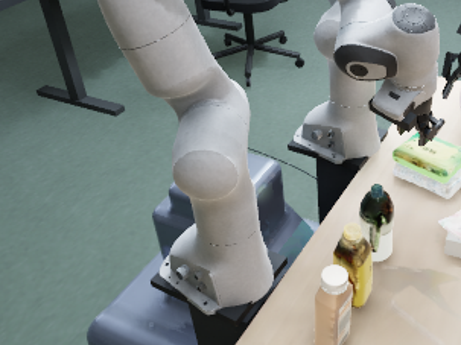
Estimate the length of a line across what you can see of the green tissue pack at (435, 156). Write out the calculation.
Physical size ~ 14.3 cm
Edge pixels: (402, 142), (460, 168)
Size in pixels = sqrt((460 - 402)**2 + (168 - 142)**2) = 64 px
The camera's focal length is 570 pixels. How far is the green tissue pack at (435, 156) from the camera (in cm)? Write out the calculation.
Depth = focal length * physical size / size in pixels = 570 * 14.3 / 64 = 127.4 cm
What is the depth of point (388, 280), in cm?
108.3
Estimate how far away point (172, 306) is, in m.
1.483
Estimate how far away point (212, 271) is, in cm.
99.2
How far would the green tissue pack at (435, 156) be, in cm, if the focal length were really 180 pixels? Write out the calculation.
Depth = focal length * physical size / size in pixels = 180 * 14.3 / 64 = 40.2 cm
